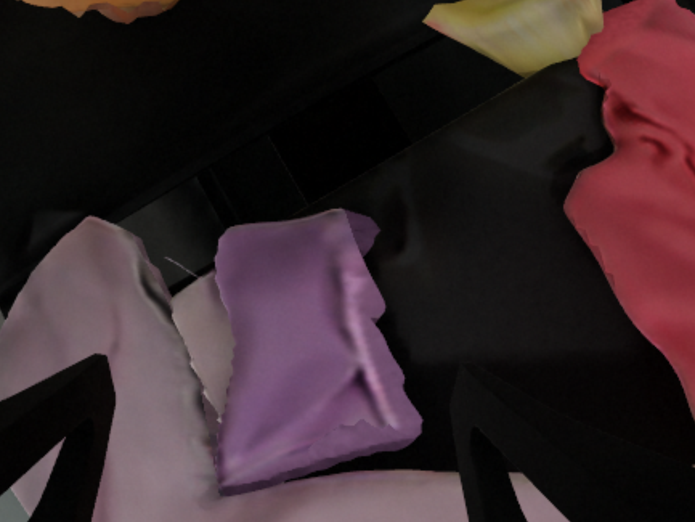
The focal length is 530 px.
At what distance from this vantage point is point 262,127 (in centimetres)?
25.9

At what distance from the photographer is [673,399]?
24.5cm

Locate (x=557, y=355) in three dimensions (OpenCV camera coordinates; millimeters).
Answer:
(102, 47, 243)

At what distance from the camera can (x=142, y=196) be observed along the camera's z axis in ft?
0.832

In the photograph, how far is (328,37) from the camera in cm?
23.6

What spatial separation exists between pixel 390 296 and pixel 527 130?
102 millimetres

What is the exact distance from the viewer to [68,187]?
0.237 m

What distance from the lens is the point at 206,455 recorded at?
0.215 meters

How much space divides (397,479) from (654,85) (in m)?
0.216

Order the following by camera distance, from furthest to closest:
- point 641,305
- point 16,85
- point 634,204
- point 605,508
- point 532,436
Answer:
point 16,85 → point 634,204 → point 641,305 → point 532,436 → point 605,508

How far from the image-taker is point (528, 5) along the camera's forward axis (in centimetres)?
22.0

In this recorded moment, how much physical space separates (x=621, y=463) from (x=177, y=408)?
0.641 ft

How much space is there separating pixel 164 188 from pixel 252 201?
413 mm

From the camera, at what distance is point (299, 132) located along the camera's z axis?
0.335 meters

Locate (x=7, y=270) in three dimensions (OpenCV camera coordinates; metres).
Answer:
(-0.180, 0.010, 0.243)

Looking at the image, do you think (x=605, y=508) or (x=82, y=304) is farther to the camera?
(x=82, y=304)

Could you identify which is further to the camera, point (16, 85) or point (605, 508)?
point (16, 85)
